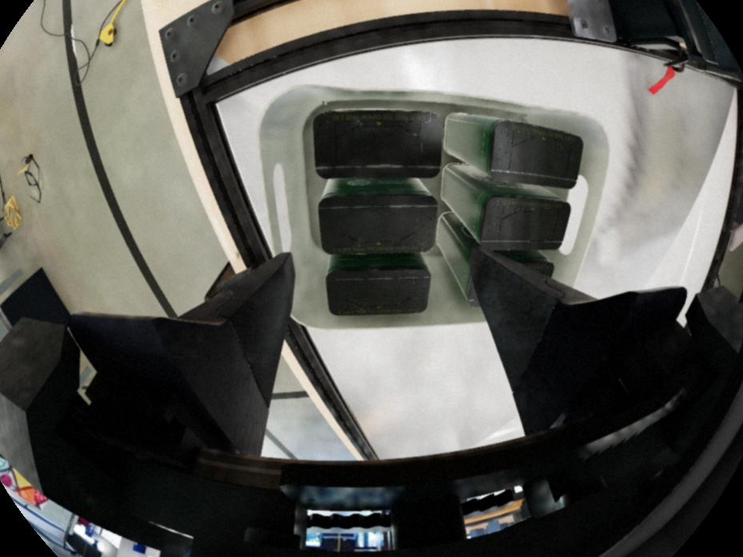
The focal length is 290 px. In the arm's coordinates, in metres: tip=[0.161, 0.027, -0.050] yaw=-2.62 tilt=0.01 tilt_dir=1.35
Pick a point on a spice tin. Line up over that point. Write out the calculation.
Spice tin: at (399, 137)
Spot straight below the gripper: (378, 228)
Gap right in the image ≈ 0.010 m
Gap up in the image ≈ 0.044 m
Image right, in the arm's axes = (cos(yaw), sin(yaw)) = (cos(-2.62), sin(-2.62)) = (-0.867, -0.498)
Image up, in the arm's axes = (-sin(yaw), cos(yaw)) = (0.498, -0.867)
Move = gap right × image right + gap up × image up = 0.010 × (-0.867, -0.498) + 0.044 × (0.498, -0.867) = (0.013, -0.043) m
Target = tip + move = (0.161, 0.027) + (0.013, -0.043) = (0.174, -0.016) m
Length of the move = √(0.013² + (-0.043)²) = 0.045 m
Lined up before the move (within 0.02 m)? 0.045 ≥ 0.02, so no
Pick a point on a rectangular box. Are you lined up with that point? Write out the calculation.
Rectangular box: at (562, 157)
Spot straight below the gripper: (378, 228)
Gap right in the image ≈ 0.099 m
Gap up in the image ≈ 0.041 m
Image right, in the arm's axes = (cos(yaw), sin(yaw)) = (cos(-2.62), sin(-2.62)) = (-0.867, -0.498)
Image up, in the arm's axes = (-sin(yaw), cos(yaw)) = (0.498, -0.867)
Move = gap right × image right + gap up × image up = 0.099 × (-0.867, -0.498) + 0.041 × (0.498, -0.867) = (-0.065, -0.085) m
Target = tip + move = (0.161, 0.027) + (-0.065, -0.085) = (0.096, -0.058) m
Length of the move = √((-0.065)² + (-0.085)²) = 0.107 m
Lined up (within 0.02 m)? 0.107 ≥ 0.02, so no
